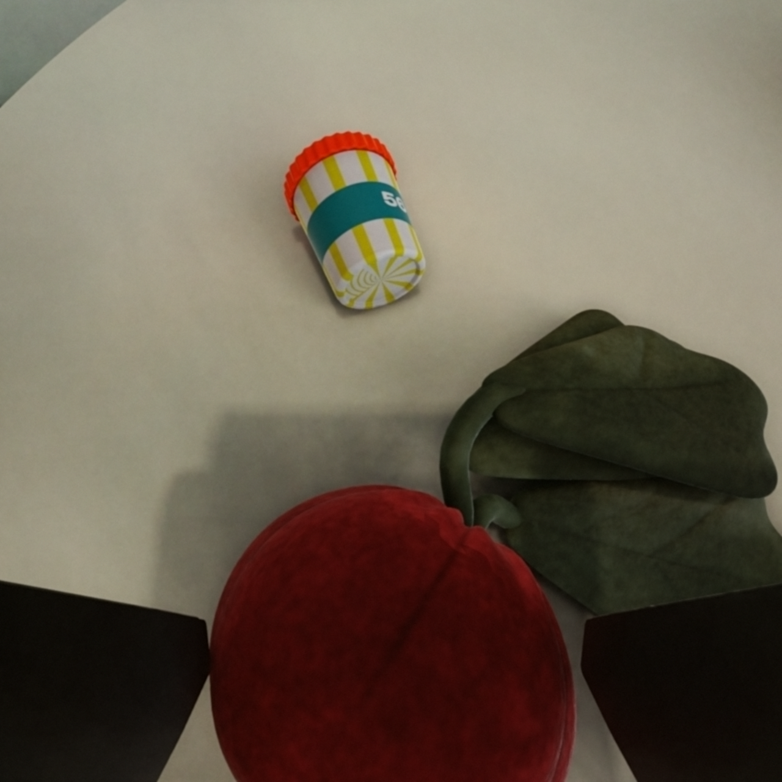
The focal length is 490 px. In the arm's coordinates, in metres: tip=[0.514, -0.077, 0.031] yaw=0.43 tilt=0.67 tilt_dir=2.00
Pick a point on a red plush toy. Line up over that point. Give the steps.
Red plush toy: at (666, 495)
Going straight down, the gripper lands at: (394, 634)
Offset right in the image: about 0.079 m
Offset up in the image: about 0.036 m
Image right, in the arm's axes = (cos(yaw), sin(yaw)) = (cos(0.43), sin(0.43)) = (0.909, 0.417)
Image up, in the arm's axes = (-sin(yaw), cos(yaw)) = (-0.417, 0.909)
Move = offset right * image right + offset up * image up = 0.079 * (0.909, 0.417) + 0.036 * (-0.417, 0.909) = (0.057, 0.066) m
Goal = tip + move = (0.514, -0.077) + (0.057, 0.066) = (0.571, -0.011) m
Distance to move = sqrt(0.057^2 + 0.066^2) = 0.087 m
Lined up before moving (within 0.02 m)? 0.087 >= 0.02, so no
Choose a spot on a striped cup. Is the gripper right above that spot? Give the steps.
Striped cup: at (361, 246)
Going straight down, the gripper lands at: (394, 634)
Offset right in the image: about -0.010 m
Offset up in the image: about 0.115 m
Image right, in the arm's axes = (cos(yaw), sin(yaw)) = (cos(0.43), sin(0.43)) = (0.909, 0.417)
Image up, in the arm's axes = (-sin(yaw), cos(yaw)) = (-0.417, 0.909)
Move = offset right * image right + offset up * image up = -0.010 * (0.909, 0.417) + 0.115 * (-0.417, 0.909) = (-0.057, 0.100) m
Goal = tip + move = (0.514, -0.077) + (-0.057, 0.100) = (0.457, 0.023) m
Distance to move = sqrt((-0.057)^2 + 0.100^2) = 0.115 m
Lined up (within 0.02 m)? 0.115 >= 0.02, so no
